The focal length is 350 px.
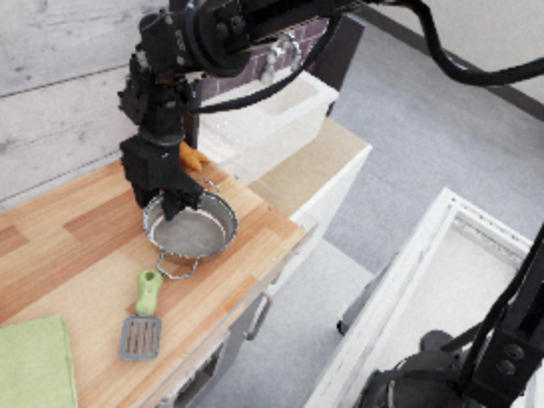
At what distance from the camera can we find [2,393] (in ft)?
0.875

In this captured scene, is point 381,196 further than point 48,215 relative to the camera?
Yes

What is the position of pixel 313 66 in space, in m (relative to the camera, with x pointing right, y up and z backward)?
(0.111, 0.323, -0.876)

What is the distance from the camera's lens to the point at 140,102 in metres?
0.306

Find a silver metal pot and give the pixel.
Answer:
(214, 221)

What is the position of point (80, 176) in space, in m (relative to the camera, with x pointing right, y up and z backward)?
(-0.224, 0.028, -0.440)

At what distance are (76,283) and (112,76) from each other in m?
0.219

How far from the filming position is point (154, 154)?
323 millimetres

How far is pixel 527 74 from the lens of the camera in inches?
4.80

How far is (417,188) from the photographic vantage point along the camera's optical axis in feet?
5.155

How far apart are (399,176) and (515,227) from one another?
592 millimetres

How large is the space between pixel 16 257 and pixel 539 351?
425mm

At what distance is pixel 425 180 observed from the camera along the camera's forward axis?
1.631 m

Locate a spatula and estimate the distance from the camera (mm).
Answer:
[148, 307], 329 mm

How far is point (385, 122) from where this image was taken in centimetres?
191.6

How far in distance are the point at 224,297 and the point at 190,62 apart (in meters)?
0.234

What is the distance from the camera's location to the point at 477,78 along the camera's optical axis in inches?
5.09

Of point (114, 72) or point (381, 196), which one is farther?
point (381, 196)
